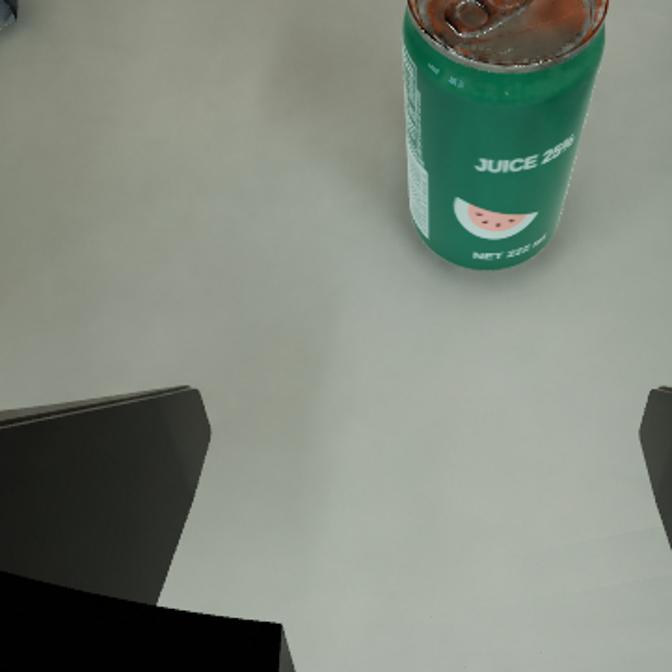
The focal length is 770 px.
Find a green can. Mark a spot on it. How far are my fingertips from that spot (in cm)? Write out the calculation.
Where the fingertips would meet: at (424, 408), depth ≈ 12.9 cm
Green can: at (479, 131), depth ≈ 21.2 cm
Forward = object depth − fingertip depth = 21.2 − 12.9 = 8.3 cm
Right of the fingertips ≈ 1.4 cm
Down from the fingertips ≈ -7.0 cm
Total distance = √(forward² + right² + down²) = √(8.3² + 1.4² + (-7.0)²) = 10.9 cm
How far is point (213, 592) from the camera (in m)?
0.240
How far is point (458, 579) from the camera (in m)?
0.242
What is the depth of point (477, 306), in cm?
28.2
